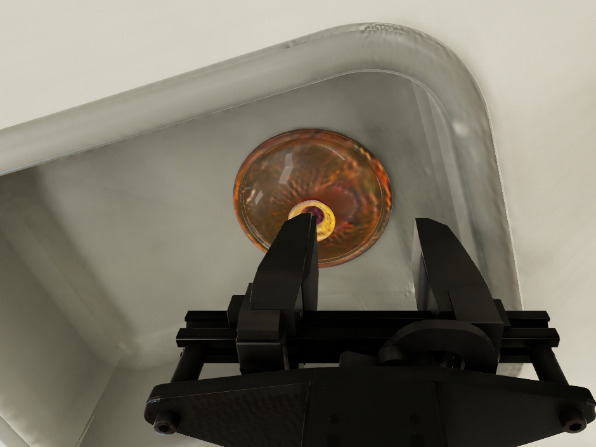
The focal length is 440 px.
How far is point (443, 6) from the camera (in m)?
0.13
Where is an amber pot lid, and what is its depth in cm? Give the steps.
Position in the image: (275, 186)
Endpoints: (236, 175), (390, 216)
Apparent size = sqrt((390 - 236)^2 + (216 - 175)^2) = 159 px
True size ≈ 8.2 cm
Depth = focal length * true size / apparent size = 440 * 8.2 / 159 = 22.7 cm
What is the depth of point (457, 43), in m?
0.14
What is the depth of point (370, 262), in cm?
25.3
